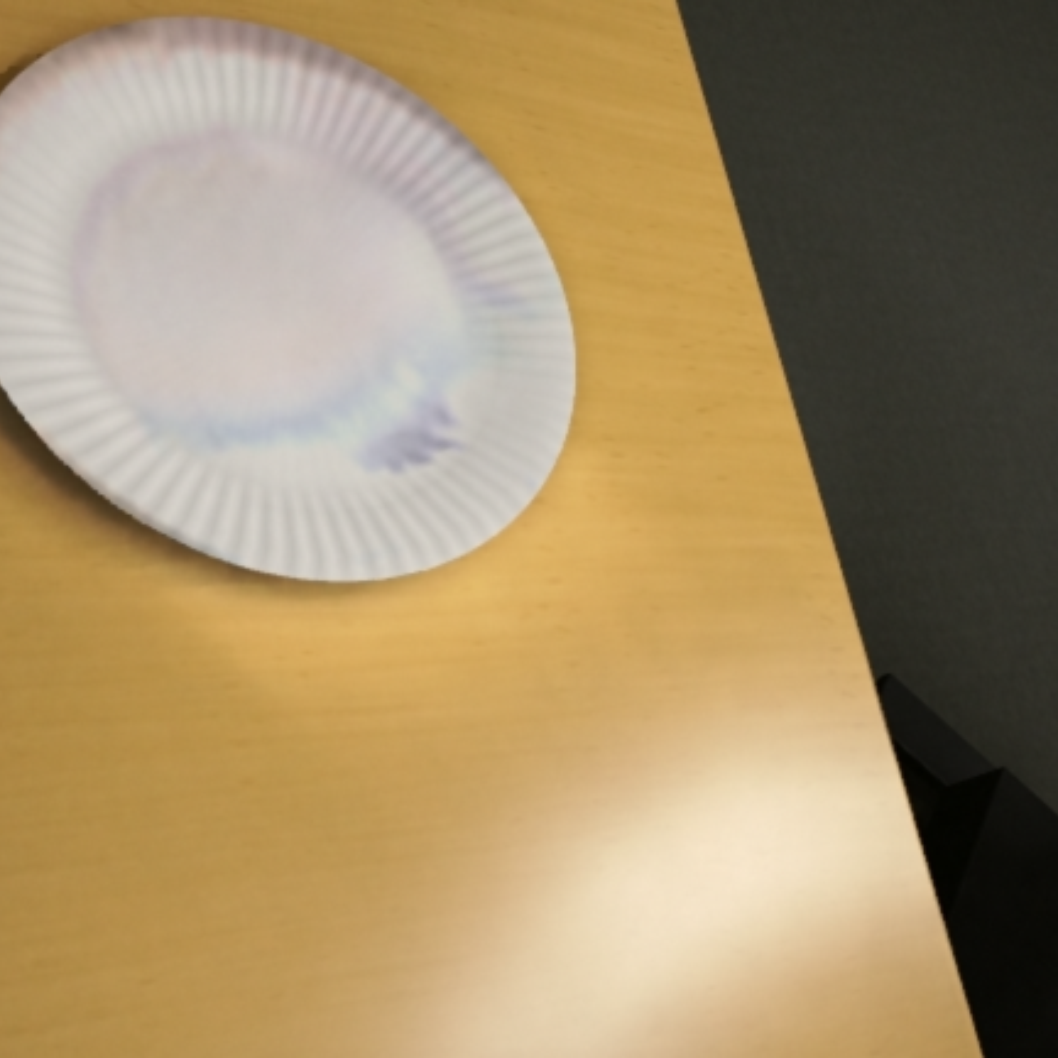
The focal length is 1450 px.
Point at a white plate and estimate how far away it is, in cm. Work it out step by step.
Position in the image: (270, 312)
Opposite edges: (30, 66), (498, 533)
Size in pixels = sqrt((498 - 30)^2 + (533 - 66)^2) = 661 px
Real size ≈ 22.7 cm
Distance = focal length * real size / size in pixels = 1450 * 22.7 / 661 = 49.8 cm
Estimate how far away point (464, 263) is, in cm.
57.2
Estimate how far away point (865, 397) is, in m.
1.815
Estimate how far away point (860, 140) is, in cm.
202.4
